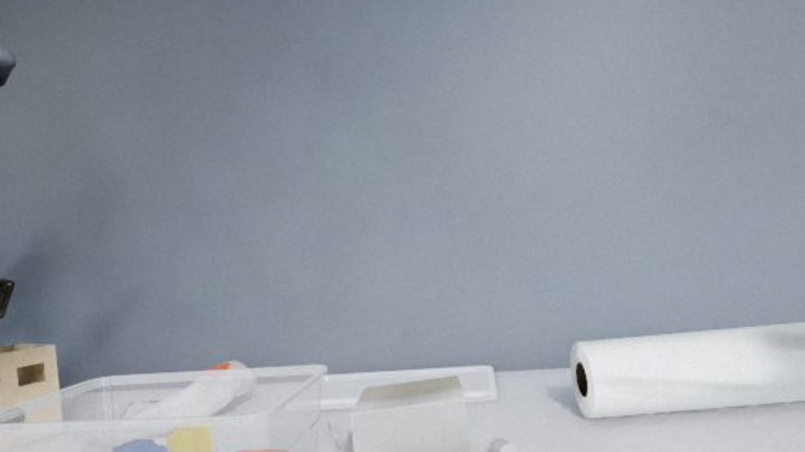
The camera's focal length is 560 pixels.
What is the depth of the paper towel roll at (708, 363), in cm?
70.0
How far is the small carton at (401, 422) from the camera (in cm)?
62.7
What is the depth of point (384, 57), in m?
1.076
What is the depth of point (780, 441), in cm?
59.9
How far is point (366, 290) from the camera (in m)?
1.091
